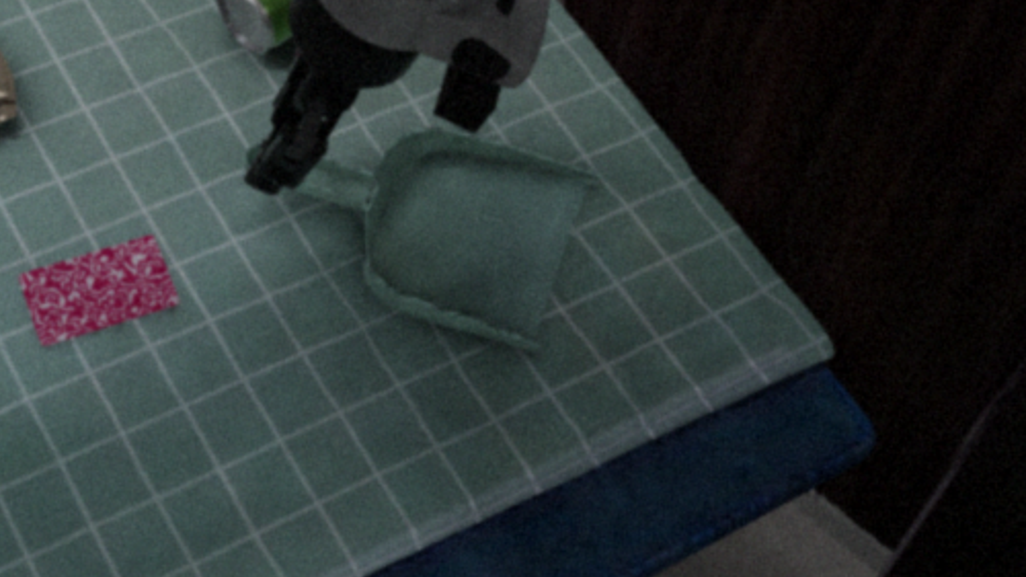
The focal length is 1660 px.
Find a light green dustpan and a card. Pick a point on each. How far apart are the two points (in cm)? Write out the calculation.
Light green dustpan: pixel (511, 222), depth ~ 105.3 cm
Card: pixel (103, 298), depth ~ 100.4 cm
Difference in the image plane ~ 25.4 cm
Depth difference = 105.3 - 100.4 = 4.9 cm
Total distance = sqrt(difference in the image plane**2 + depth difference**2) = sqrt(25.4**2 + 4.9**2) = 25.9 cm
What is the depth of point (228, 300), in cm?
101.0
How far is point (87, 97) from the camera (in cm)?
109.9
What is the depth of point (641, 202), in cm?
107.1
